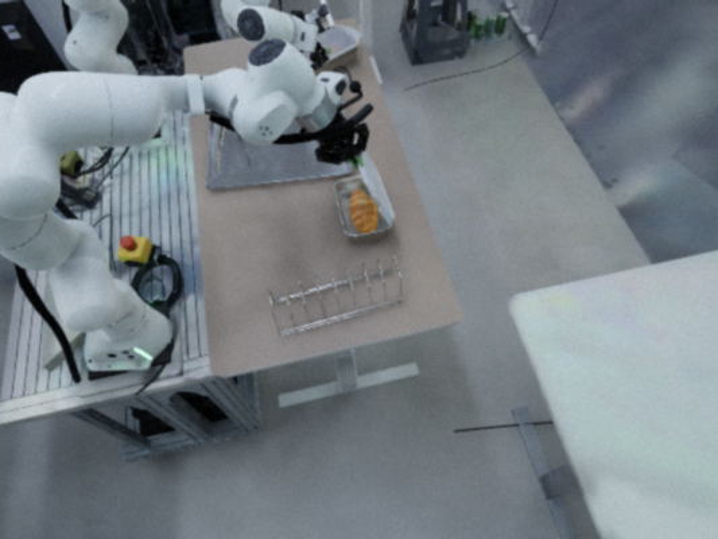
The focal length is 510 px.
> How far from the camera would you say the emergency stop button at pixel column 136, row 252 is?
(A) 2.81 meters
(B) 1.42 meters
B
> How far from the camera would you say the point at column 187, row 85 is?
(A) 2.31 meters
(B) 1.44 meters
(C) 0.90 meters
C
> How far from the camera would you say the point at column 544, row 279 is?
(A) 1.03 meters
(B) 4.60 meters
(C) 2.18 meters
C
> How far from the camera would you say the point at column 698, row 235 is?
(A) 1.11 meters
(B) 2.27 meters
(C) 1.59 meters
B
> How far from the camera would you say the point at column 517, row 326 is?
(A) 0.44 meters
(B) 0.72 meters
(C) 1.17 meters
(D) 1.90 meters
C
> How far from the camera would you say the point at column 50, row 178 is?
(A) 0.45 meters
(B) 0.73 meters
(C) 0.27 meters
B
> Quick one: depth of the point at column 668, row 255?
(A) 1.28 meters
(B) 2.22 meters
B
